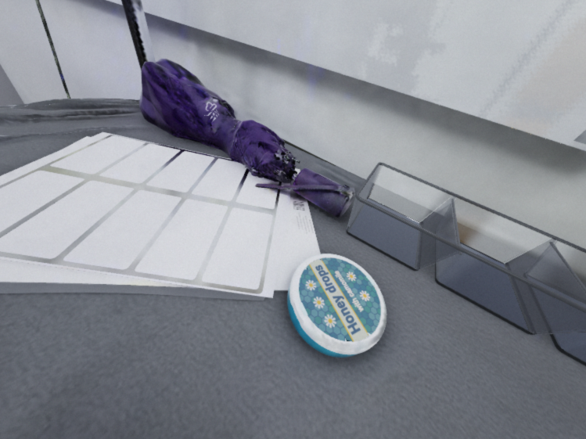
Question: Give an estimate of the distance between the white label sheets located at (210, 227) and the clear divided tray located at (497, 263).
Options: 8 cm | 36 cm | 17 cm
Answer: 36 cm

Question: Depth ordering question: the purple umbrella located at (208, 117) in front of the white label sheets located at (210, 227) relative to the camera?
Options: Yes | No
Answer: No

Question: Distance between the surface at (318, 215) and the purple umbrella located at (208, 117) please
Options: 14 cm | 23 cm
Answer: 23 cm

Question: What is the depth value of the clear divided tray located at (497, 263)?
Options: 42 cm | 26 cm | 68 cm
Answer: 26 cm

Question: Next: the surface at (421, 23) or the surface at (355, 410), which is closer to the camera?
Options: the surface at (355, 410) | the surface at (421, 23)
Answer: the surface at (355, 410)

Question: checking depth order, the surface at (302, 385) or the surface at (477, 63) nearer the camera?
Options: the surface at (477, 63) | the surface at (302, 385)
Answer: the surface at (302, 385)

